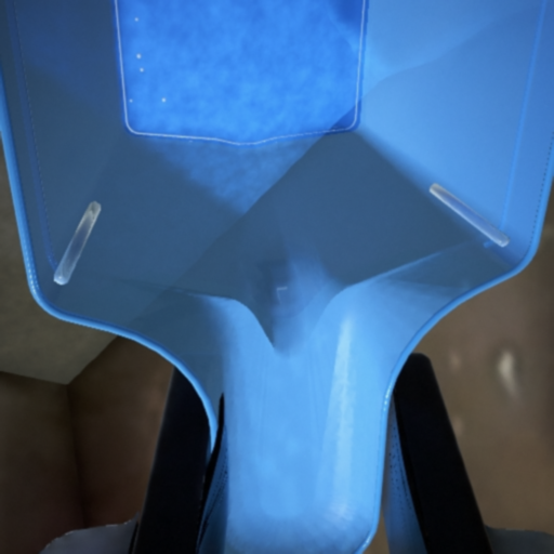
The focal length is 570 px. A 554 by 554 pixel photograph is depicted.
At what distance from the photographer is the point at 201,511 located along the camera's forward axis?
6.2cm

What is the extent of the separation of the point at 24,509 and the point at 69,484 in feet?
0.07

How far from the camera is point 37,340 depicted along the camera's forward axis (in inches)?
7.70

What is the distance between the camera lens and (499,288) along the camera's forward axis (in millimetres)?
128

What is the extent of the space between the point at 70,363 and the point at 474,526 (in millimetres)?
178

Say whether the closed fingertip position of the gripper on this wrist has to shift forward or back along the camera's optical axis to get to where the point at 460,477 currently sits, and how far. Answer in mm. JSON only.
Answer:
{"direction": "back", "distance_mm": 25}

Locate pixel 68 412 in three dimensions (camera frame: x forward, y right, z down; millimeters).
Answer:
(211, -77, 50)

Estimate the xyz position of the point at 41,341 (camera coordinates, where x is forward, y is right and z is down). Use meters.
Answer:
(0.197, -0.081, 0.022)

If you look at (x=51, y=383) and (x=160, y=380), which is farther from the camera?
(x=51, y=383)

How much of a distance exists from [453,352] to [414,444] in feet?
0.21

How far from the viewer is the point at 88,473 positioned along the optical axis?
192mm

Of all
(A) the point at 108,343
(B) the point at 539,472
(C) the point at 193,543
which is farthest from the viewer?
(A) the point at 108,343

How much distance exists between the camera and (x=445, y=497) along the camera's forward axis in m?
0.06

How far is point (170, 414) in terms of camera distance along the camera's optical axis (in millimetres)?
73

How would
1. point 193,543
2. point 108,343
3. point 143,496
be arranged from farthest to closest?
point 108,343, point 143,496, point 193,543

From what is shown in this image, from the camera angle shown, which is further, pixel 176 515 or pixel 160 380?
pixel 160 380

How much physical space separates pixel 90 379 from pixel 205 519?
16.0 cm

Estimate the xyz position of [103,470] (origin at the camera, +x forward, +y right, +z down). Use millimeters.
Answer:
(188, -57, 63)

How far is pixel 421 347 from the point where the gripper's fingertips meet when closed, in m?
0.05

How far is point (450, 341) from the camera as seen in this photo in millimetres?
131

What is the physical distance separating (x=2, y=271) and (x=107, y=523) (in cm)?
8.3

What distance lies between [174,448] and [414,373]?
0.03m

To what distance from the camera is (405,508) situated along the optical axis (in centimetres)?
6.7

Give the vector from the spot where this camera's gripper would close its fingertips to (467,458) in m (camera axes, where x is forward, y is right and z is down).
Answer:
(0.029, 0.036, 0.019)

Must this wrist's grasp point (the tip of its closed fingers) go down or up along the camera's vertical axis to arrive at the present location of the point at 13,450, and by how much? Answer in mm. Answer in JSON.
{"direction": "down", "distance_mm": 36}

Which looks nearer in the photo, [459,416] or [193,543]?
[193,543]

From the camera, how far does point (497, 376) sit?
0.12 meters
